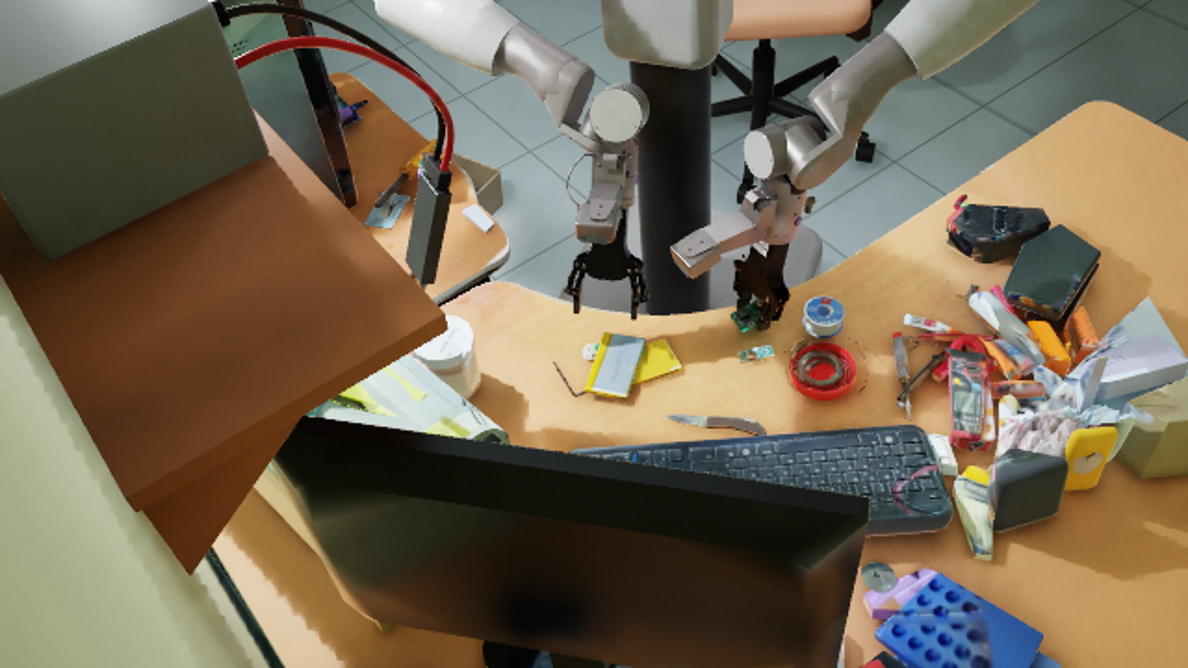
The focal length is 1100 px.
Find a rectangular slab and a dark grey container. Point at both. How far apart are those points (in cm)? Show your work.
Rectangular slab: at (622, 355), depth ~ 148.0 cm
Dark grey container: at (1023, 472), depth ~ 122.2 cm
Offset across the image ~ 45.5 cm
Depth offset = 148.0 - 122.2 = 25.8 cm
Straight-line distance = sqrt(offset across the image**2 + depth offset**2) = sqrt(45.5**2 + 25.8**2) = 52.3 cm
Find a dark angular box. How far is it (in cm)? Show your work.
Position in the image: (1045, 262)
Opposite edges: (1019, 253), (1078, 292)
Size in the image = sqrt((1078 - 1019)**2 + (292 - 253)**2) = 71 px
True size ~ 9.5 cm
Depth = focal length * true size / size in the image = 1100 * 9.5 / 71 = 147.2 cm
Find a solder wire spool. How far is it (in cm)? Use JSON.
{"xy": [821, 323], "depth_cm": 147.5}
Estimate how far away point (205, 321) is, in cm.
79.9
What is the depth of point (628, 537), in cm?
90.1
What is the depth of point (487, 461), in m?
0.91
